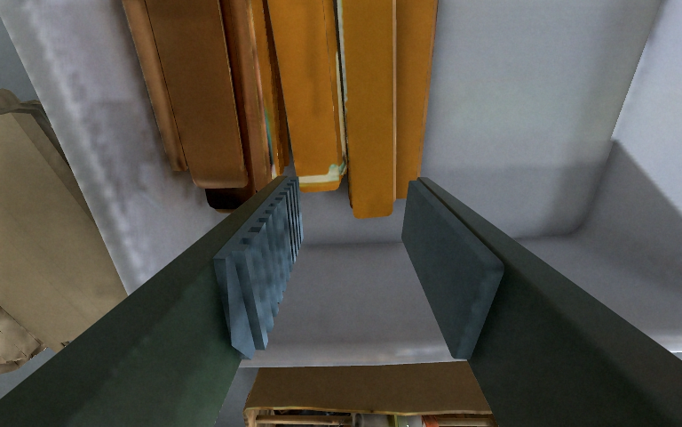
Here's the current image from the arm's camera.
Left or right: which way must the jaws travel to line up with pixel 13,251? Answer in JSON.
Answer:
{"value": "left"}
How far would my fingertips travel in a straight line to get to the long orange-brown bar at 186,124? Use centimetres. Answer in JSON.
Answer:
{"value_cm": 8}
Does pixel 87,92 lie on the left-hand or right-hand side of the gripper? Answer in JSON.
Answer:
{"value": "left"}
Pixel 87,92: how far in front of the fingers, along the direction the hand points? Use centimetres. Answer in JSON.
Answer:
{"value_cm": 1}
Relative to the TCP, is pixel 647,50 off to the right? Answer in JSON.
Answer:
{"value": true}
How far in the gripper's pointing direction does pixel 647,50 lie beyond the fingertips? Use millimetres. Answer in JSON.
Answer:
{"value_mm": 100}
